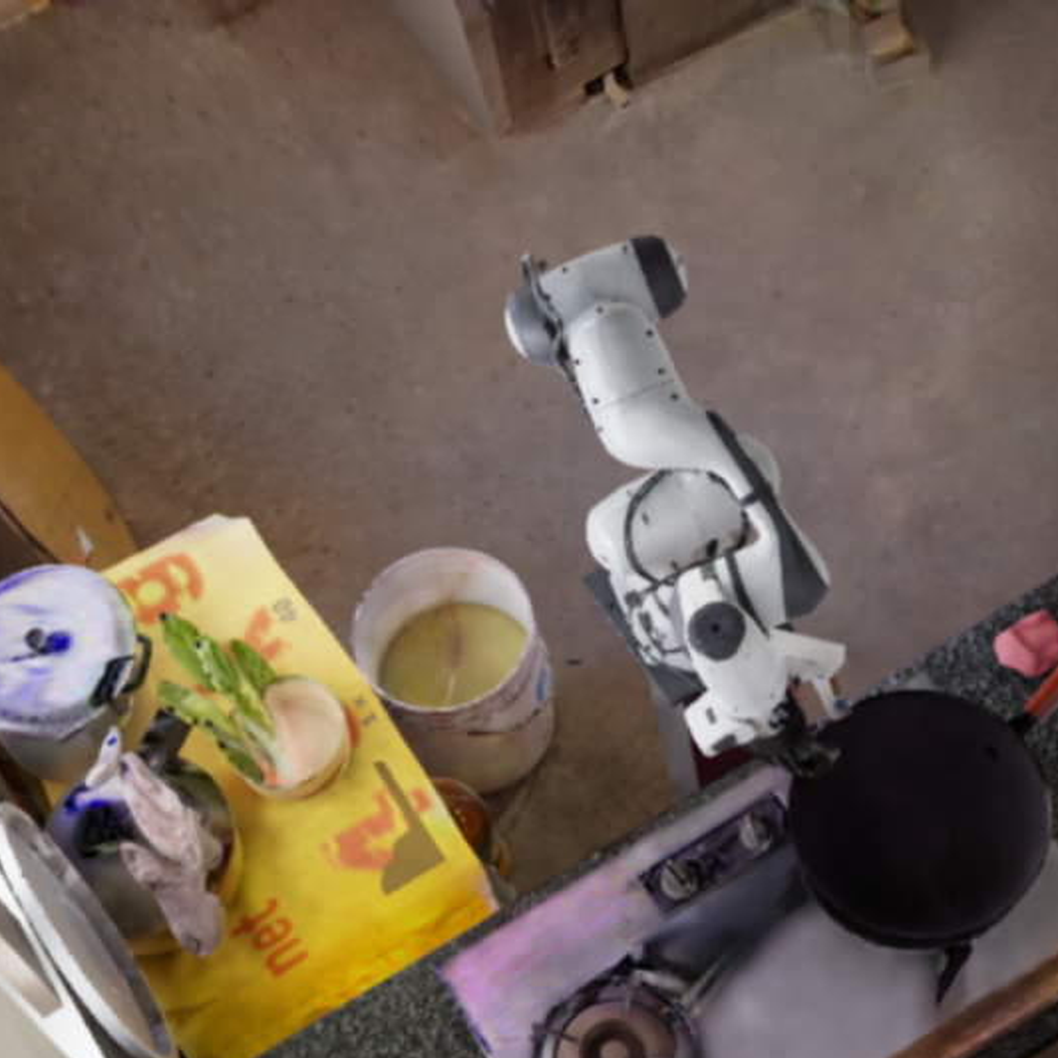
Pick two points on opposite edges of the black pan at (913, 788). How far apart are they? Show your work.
Actual span ≈ 31.3 cm
Edges: (789, 787), (1049, 839)
Apparent span = √((1049 − 789)² + (839 − 787)²) = 265 px
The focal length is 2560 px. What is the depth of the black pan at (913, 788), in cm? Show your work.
Distance = focal length × actual span ÷ apparent span = 2560 × 31.3 ÷ 265 = 302.4 cm
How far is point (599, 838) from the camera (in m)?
4.220
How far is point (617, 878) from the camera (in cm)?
329.0
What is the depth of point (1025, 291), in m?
4.578
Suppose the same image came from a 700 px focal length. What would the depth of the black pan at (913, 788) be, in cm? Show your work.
Distance = focal length × actual span ÷ apparent span = 700 × 31.3 ÷ 265 = 82.7 cm
